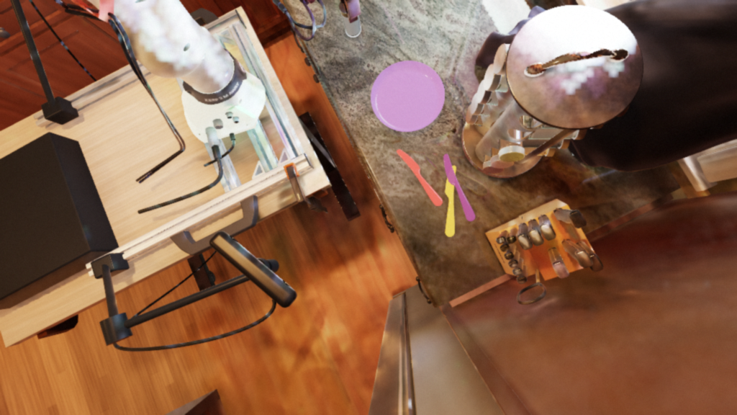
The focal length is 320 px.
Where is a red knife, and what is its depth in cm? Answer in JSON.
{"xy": [432, 193], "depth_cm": 77.9}
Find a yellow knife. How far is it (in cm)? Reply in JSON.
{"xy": [450, 190], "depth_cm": 77.9}
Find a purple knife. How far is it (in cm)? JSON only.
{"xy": [462, 197], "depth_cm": 76.8}
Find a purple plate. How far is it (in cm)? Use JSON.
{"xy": [407, 96], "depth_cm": 81.6}
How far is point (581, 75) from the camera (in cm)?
44.1
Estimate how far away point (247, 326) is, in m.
0.51
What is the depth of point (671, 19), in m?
0.49
